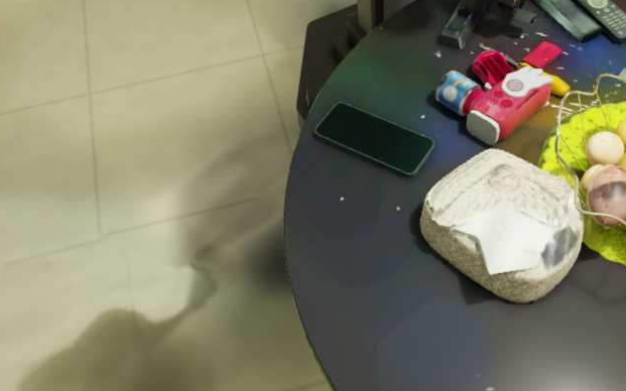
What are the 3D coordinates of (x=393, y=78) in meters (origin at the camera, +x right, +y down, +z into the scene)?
(0.133, -0.192, 1.170)

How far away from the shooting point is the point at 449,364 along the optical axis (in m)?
0.868

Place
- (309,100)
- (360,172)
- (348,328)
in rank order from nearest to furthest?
1. (348,328)
2. (360,172)
3. (309,100)

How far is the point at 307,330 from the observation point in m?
0.912

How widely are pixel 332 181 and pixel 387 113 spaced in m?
0.157

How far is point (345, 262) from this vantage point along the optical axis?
38.11 inches

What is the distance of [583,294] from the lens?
909 millimetres

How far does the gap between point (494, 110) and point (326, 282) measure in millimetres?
357

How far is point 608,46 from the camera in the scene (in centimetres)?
117.3

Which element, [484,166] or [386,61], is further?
[386,61]

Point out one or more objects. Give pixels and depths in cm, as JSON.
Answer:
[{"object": "wire fruit basket", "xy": [558, 131], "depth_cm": 91.2}, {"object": "blue cylindrical container", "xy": [456, 82], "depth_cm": 107.9}, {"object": "phone", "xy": [357, 136], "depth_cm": 108.8}, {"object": "pale round fruit", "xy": [601, 144], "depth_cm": 95.3}, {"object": "off-white rounded block", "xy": [470, 216], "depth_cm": 92.2}]

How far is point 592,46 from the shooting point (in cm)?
117.7

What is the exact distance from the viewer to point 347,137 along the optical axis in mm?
1089

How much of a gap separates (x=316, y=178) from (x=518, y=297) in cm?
34.1

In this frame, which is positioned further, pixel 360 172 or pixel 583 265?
pixel 360 172

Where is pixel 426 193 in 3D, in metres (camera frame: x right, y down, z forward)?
(0.165, -0.004, 1.026)

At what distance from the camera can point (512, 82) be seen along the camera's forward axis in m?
1.064

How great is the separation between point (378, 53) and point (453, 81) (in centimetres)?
17.9
